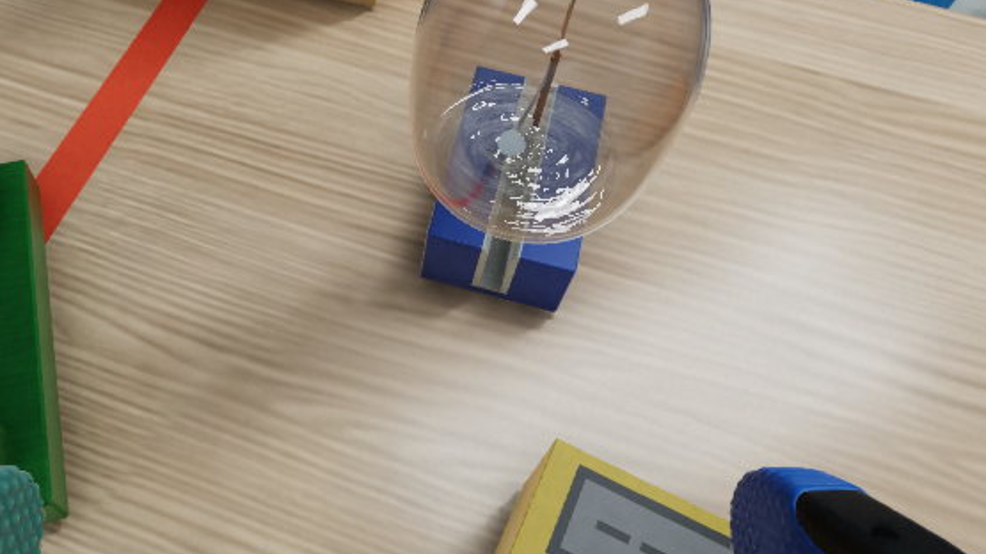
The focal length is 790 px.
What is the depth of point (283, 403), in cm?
26.6
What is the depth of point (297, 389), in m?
0.269
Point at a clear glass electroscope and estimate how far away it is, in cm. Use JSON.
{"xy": [601, 71], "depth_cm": 19.9}
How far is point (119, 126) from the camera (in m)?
0.323
